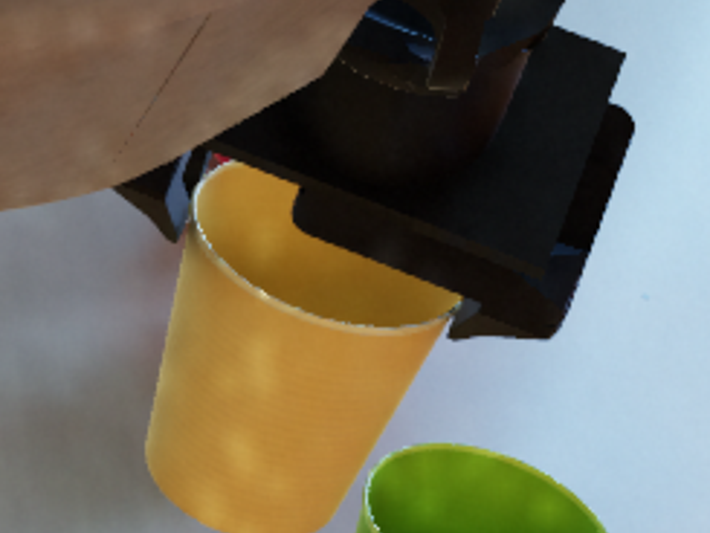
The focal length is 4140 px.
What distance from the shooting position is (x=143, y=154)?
86.9cm

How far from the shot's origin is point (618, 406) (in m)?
1.389

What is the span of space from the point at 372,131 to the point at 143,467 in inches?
13.01

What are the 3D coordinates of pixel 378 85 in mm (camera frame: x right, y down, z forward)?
(5, -41, 949)

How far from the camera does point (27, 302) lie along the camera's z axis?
132.8cm

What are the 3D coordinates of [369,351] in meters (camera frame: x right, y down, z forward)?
(0.004, 0.022, 1.052)

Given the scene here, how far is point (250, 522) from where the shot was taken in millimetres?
1089

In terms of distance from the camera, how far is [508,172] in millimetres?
995

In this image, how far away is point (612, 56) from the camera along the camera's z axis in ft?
3.330

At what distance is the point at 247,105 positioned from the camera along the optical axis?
88.1cm

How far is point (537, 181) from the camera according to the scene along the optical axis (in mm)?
995

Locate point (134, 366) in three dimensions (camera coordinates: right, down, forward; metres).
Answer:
(-0.070, 0.032, 1.318)

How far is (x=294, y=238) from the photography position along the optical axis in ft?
3.654
